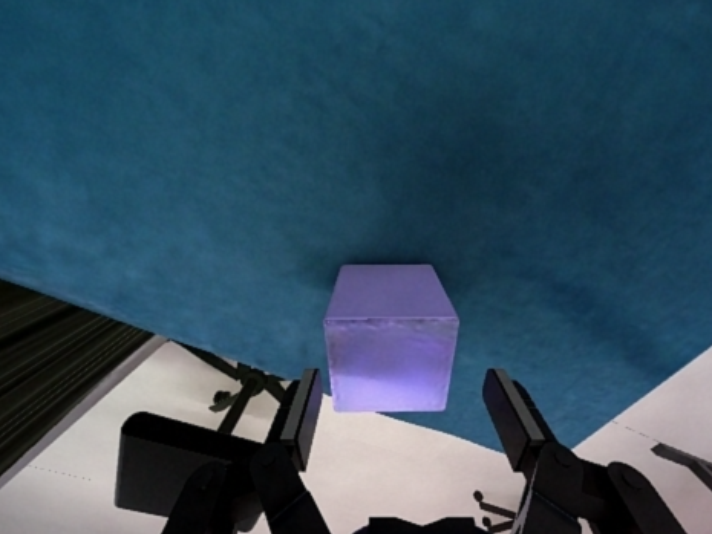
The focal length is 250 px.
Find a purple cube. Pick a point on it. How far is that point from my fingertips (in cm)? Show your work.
Where the fingertips would meet: pixel (402, 372), depth ≈ 13.8 cm
Purple cube: pixel (398, 311), depth ≈ 13.3 cm
Ahead = object depth − fingertip depth = 13.3 − 13.8 = -0.5 cm
Right of the fingertips ≈ -0.2 cm
Down from the fingertips ≈ -3.3 cm
Straight-line distance = √(ahead² + right² + down²) = √((-0.5)² + (-0.2)² + (-3.3)²) = 3.3 cm
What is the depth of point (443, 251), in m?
0.190
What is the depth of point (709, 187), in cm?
17.2
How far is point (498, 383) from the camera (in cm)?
11.7
